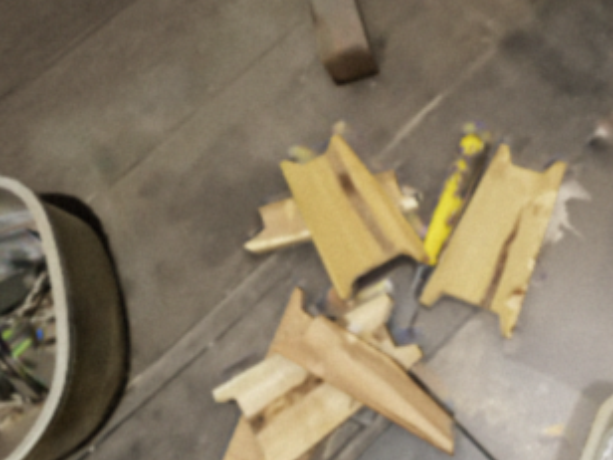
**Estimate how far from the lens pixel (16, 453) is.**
41.9 cm.

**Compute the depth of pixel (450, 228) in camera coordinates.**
39.5 cm.

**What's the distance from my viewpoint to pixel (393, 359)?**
37.8 cm.

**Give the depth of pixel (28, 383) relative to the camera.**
49.9 cm.

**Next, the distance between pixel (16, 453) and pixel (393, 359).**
25.3 cm.

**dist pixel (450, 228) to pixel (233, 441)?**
23.6 cm.

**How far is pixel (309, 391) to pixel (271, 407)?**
3.1 cm.

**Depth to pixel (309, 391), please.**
40.2 cm.

